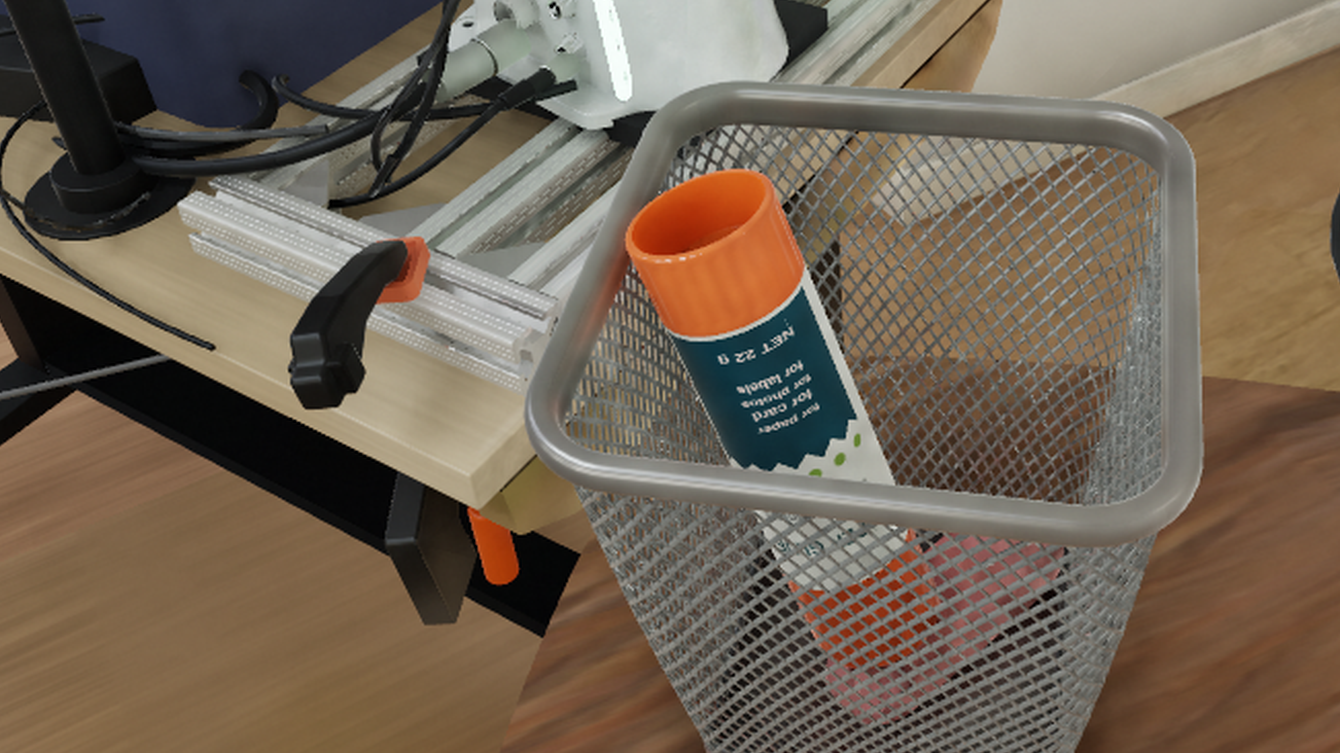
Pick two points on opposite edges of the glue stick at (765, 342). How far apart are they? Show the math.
Physical size ≈ 2.6 cm
Edge pixels: (687, 374), (827, 317)
Apparent size = √((827 - 687)² + (374 - 317)²) = 151 px
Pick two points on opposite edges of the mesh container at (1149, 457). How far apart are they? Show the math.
Physical size ≈ 9.6 cm
Edge pixels: (526, 430), (1201, 468)
Apparent size = √((1201 - 526)² + (468 - 430)²) = 676 px
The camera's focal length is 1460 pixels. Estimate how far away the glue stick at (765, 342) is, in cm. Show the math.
Distance = focal length · physical size / apparent size = 1460 · 2.6 / 151 = 25.1 cm
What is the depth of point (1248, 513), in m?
0.33
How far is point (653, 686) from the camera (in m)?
0.30
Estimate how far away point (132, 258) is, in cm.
84.5
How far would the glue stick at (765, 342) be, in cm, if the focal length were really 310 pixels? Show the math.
Distance = focal length · physical size / apparent size = 310 · 2.6 / 151 = 5.3 cm
